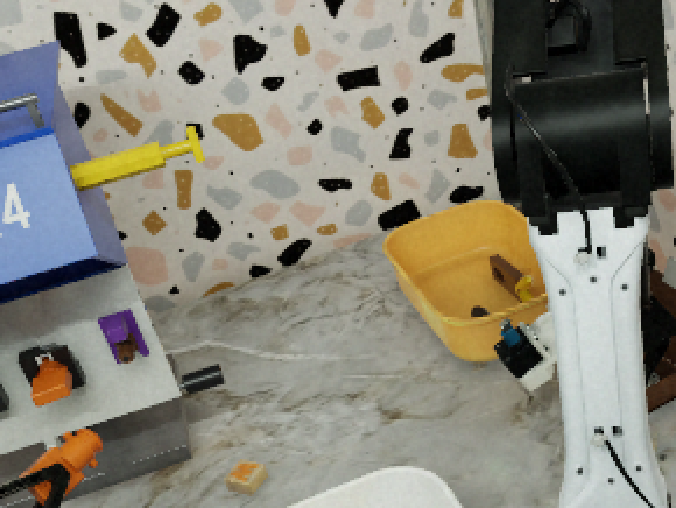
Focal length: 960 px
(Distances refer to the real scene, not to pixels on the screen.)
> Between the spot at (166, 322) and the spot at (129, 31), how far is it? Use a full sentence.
Between the spot at (129, 31) and the spot at (166, 322), the distance is 33.8 cm.
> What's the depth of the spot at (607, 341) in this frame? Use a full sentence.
From where the picture was taken, the spot at (607, 341) is about 50.4 cm away.
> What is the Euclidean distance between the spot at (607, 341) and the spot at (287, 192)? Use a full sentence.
The straight-line distance between the spot at (607, 341) and the spot at (287, 192) is 78.6 cm.
